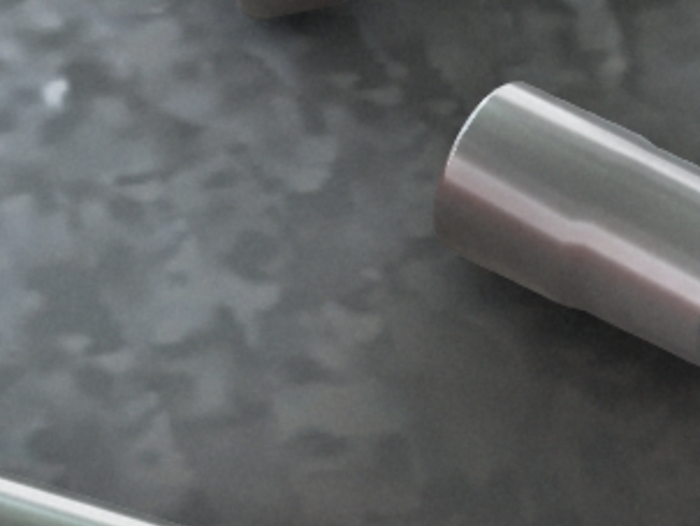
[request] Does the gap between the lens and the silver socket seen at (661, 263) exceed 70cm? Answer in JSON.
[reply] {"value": false}
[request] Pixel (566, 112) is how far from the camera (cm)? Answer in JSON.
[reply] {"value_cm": 41.4}
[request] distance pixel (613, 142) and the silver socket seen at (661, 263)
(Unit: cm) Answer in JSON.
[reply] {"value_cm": 1.7}
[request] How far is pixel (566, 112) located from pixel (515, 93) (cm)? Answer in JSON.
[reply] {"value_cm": 0.7}
